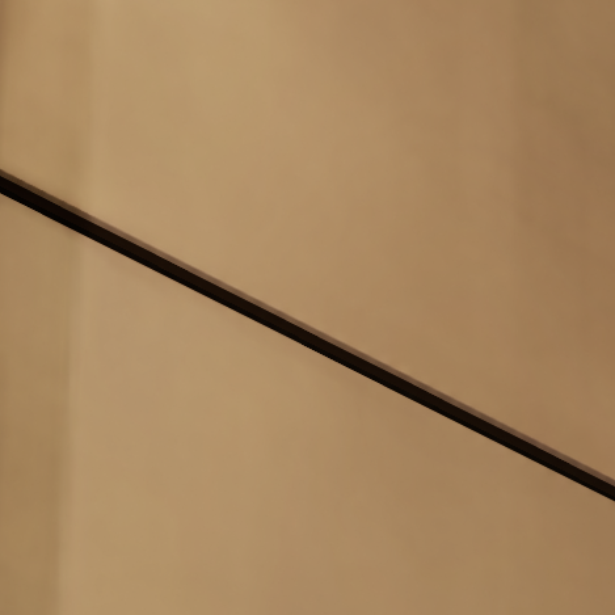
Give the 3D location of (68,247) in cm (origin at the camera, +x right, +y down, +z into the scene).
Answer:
(-8.9, -2.2, 147.7)

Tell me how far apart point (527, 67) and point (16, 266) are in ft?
1.255

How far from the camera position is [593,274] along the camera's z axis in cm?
176.4

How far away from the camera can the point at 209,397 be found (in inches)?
59.95

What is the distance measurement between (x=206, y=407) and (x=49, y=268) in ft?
0.311

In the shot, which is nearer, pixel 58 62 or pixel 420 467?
pixel 58 62

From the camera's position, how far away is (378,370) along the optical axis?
1625 millimetres

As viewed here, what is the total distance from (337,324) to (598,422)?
18.4 cm

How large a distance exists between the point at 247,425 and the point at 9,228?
0.465 feet

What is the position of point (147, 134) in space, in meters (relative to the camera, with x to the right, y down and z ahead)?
(-0.062, -0.067, 1.533)

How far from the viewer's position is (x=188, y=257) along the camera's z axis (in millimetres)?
1535

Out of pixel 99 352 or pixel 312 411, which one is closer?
pixel 99 352

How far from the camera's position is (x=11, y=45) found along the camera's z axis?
148.0 cm

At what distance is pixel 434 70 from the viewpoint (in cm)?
170.2

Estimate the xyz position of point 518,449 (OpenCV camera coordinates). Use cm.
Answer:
(9.0, 6.0, 169.4)

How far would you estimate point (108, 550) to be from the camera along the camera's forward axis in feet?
4.771

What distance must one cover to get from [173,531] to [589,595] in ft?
0.903

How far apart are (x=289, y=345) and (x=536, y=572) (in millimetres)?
174

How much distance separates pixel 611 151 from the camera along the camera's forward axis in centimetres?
180.1

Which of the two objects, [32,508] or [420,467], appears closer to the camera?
[32,508]

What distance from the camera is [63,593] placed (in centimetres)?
142.9
